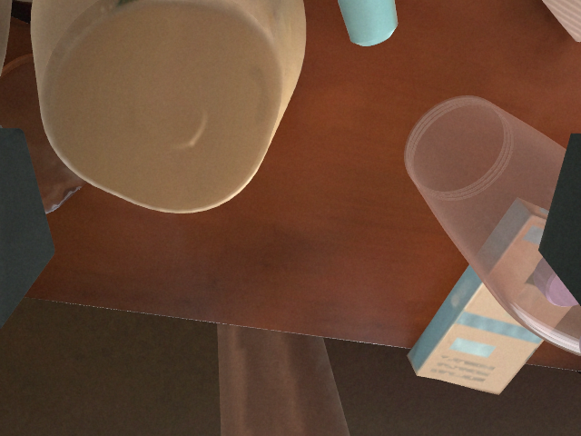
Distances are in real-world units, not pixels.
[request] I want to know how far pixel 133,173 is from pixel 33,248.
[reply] approximately 7.6 centimetres
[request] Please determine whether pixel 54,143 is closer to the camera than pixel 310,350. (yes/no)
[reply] yes
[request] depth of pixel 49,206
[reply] approximately 33.5 centimetres
